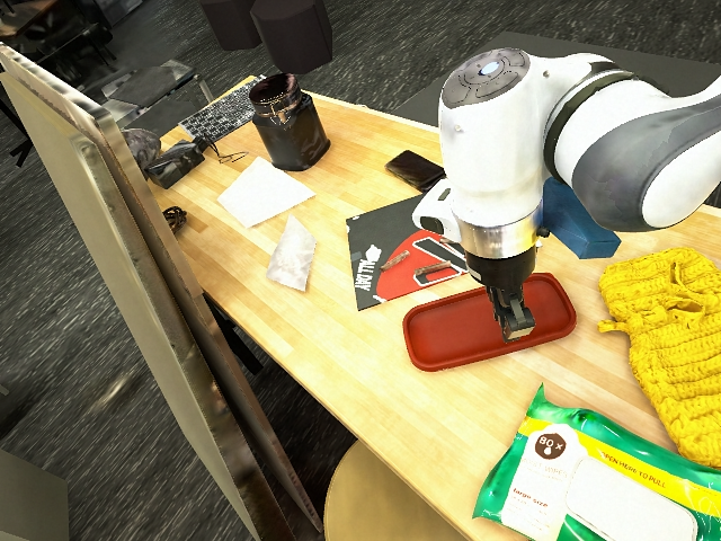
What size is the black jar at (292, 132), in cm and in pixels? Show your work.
Real span ≈ 20.6 cm
Endpoints: (268, 78), (308, 169)
Apparent span = √((308 − 268)² + (169 − 78)²) = 99 px
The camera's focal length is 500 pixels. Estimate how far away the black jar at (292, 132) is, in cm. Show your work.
Depth = focal length × real span ÷ apparent span = 500 × 20.6 ÷ 99 = 104.0 cm
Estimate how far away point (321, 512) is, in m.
1.583
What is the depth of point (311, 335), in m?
0.796
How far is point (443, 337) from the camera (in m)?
0.723
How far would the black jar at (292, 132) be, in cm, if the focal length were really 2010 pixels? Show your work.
Depth = focal length × real span ÷ apparent span = 2010 × 20.6 ÷ 99 = 418.2 cm
